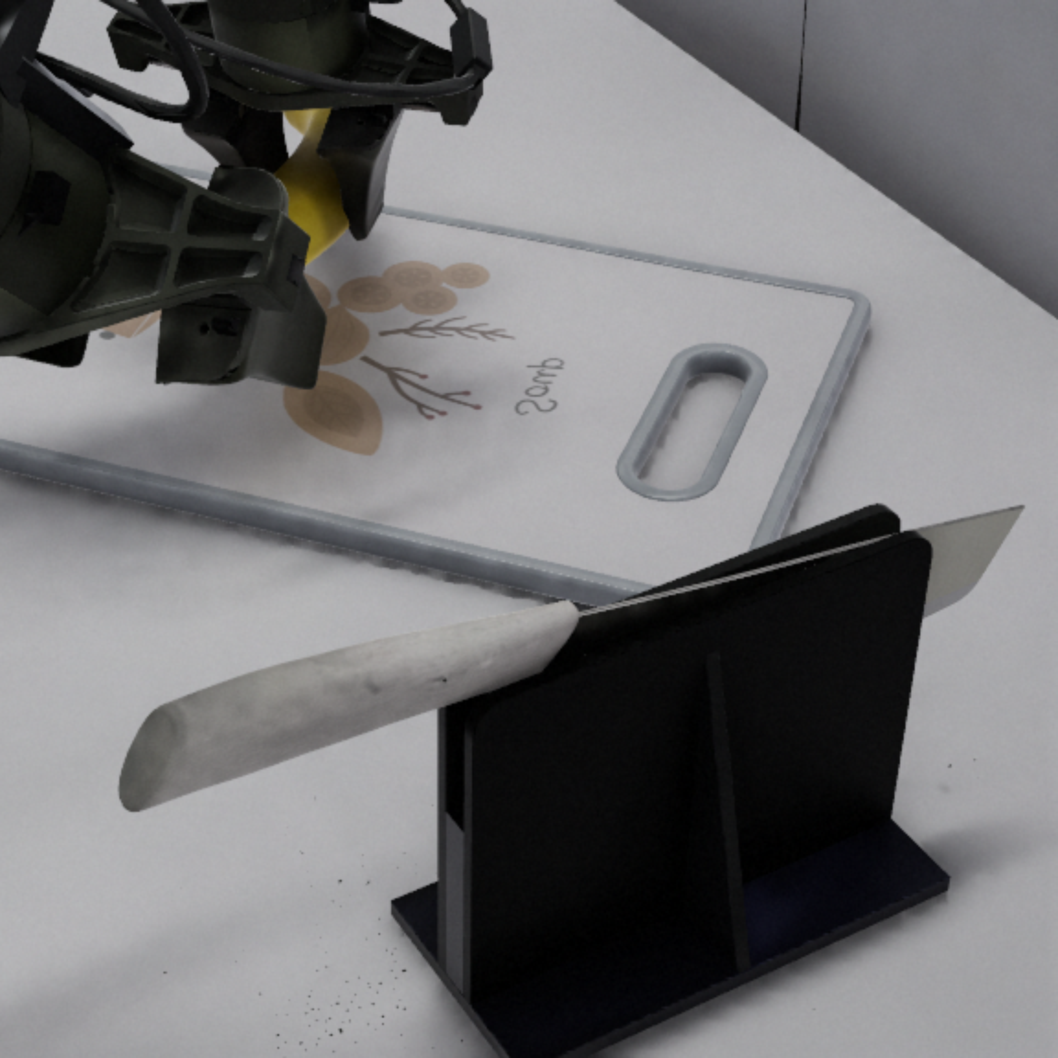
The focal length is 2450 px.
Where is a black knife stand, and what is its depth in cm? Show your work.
Location: (774, 805)
Edges: (396, 923), (912, 686)
Span in the image = √((912 - 396)² + (923 - 686)²) = 568 px
Real span ≈ 17.4 cm
Distance = focal length · real span / span in the image = 2450 · 17.4 / 568 = 75.1 cm
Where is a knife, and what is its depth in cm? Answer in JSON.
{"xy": [269, 711], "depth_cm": 62.3}
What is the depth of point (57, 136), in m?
0.563
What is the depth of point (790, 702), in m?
0.727
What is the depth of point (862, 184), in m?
1.115
